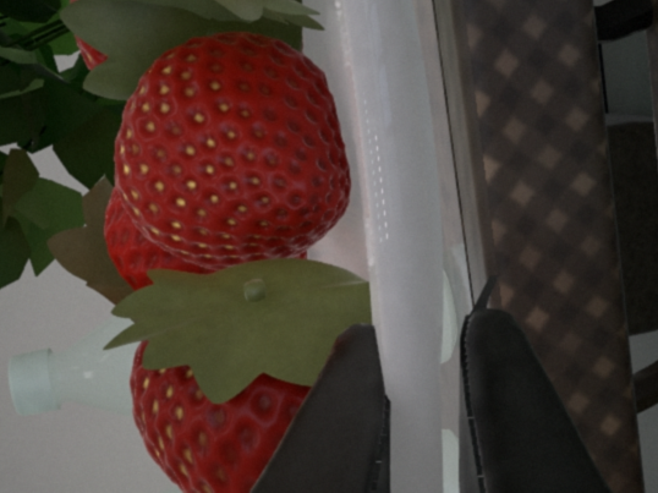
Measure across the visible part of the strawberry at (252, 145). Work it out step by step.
Real span ≈ 3.0 cm
Edge pixels: (115, 169), (341, 130)
Apparent span = √((341 − 115)² + (169 − 130)²) = 229 px
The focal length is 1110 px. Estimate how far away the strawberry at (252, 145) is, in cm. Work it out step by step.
Distance = focal length × real span ÷ apparent span = 1110 × 3.0 ÷ 229 = 14.5 cm
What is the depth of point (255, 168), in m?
0.133
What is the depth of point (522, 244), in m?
0.516
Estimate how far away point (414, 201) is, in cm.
8.0
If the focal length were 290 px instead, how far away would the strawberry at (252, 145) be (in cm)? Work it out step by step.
Distance = focal length × real span ÷ apparent span = 290 × 3.0 ÷ 229 = 3.8 cm
